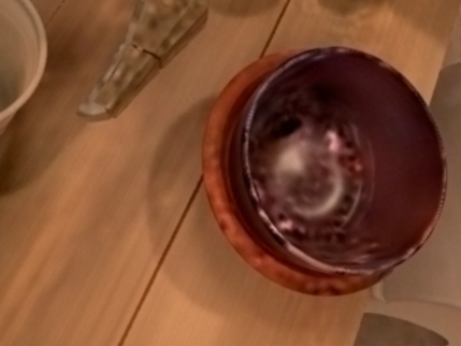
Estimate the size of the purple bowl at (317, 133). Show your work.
True size ≈ 14.6 cm
Edge pixels: (240, 112), (440, 212)
Apparent size = sqrt((440 - 240)^2 + (212 - 112)^2) = 224 px
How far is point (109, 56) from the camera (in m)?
0.425
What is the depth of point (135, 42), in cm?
30.2
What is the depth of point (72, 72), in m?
0.411
